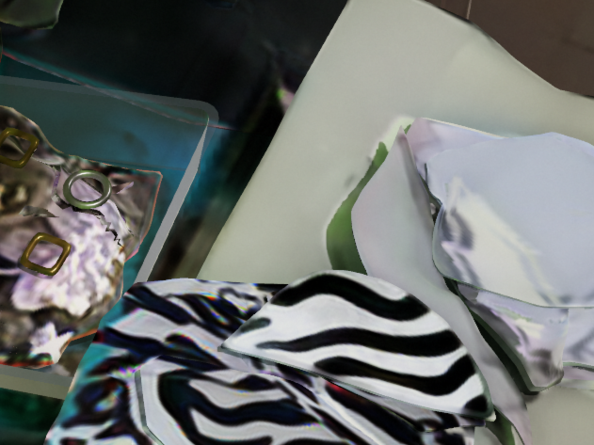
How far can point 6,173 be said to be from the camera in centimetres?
81.8

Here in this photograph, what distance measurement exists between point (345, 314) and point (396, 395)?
0.125ft

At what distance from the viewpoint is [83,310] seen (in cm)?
80.6

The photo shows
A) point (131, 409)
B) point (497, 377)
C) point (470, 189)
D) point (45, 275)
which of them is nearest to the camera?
point (131, 409)

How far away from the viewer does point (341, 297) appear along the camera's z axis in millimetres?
654

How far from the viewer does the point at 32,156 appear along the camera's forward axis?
85.1 cm

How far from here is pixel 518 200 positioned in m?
0.707

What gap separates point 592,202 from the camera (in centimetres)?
70.3

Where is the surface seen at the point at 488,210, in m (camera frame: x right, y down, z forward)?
(0.080, -0.005, 0.706)

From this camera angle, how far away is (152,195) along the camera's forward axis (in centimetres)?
86.5

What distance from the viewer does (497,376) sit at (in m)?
0.659

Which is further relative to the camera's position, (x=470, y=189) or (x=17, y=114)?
(x=17, y=114)

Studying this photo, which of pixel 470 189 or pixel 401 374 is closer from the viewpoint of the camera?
pixel 401 374

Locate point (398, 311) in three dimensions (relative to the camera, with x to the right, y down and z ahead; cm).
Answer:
(4.0, 3.5, 65.7)

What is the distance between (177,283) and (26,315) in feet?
0.573

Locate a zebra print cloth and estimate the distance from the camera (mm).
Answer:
[427,355], 649 mm

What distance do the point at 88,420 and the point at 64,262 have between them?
183 millimetres

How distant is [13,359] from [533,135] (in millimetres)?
274
